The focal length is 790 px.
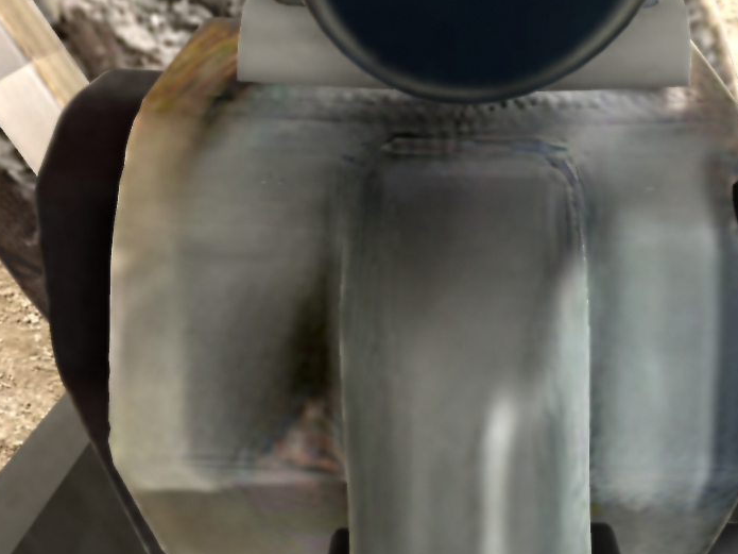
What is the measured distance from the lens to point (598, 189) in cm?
11.8

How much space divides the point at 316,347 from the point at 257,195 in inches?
0.98

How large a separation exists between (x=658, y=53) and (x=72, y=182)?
0.106 metres

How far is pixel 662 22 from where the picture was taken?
133mm

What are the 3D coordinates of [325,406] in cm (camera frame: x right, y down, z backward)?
(-0.6, 1.9, -12.0)

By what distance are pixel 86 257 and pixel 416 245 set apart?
70mm

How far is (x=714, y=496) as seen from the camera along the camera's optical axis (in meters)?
0.123

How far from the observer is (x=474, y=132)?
12.4 centimetres

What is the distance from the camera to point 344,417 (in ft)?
0.336

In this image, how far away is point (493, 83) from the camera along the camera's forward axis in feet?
0.264

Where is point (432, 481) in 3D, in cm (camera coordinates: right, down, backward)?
(0.8, 2.3, -9.2)

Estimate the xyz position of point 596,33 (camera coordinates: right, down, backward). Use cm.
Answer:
(2.3, -2.5, -7.6)

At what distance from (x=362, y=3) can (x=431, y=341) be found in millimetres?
43

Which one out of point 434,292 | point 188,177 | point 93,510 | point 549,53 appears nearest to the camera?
point 549,53

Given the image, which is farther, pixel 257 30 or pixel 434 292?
pixel 257 30

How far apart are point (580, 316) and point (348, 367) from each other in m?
0.031

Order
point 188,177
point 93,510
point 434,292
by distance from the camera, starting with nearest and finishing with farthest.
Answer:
point 434,292
point 188,177
point 93,510

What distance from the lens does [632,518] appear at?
0.424ft

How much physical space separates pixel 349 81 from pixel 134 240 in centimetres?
4.5

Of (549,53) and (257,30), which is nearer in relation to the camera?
(549,53)

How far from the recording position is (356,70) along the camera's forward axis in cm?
13.7

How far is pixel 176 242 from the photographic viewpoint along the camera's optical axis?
4.77 inches

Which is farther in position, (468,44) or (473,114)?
(473,114)
